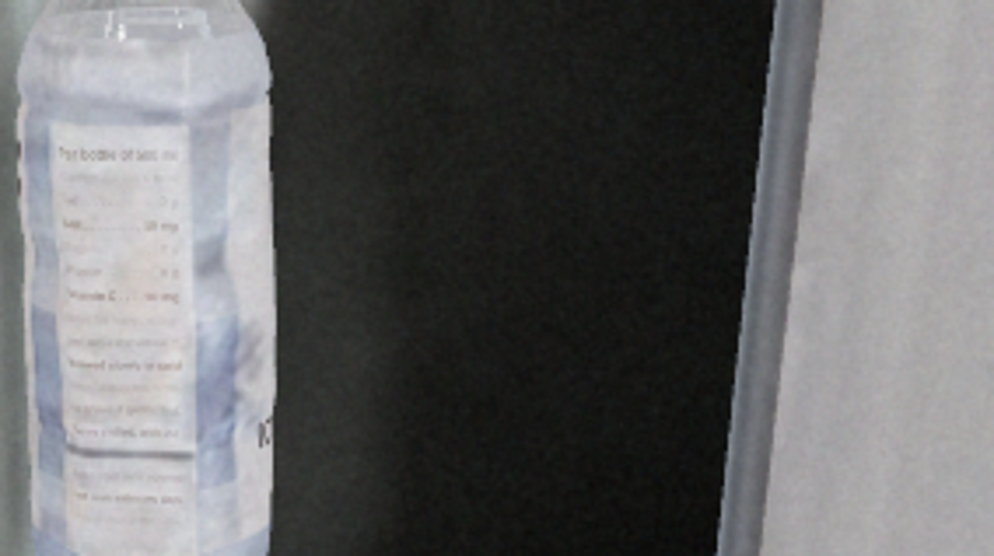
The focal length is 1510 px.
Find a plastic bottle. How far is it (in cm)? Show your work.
Position in the image: (127, 78)
Edge pixels: (25, 260), (272, 253)
Span in the image = √((272 − 25)² + (260 − 253)²) = 247 px
Physical span ≈ 6.1 cm
Distance = focal length × physical span ÷ span in the image = 1510 × 6.1 ÷ 247 = 37.3 cm
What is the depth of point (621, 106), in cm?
41.8
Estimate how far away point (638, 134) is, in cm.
42.0
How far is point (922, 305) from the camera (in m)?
0.187
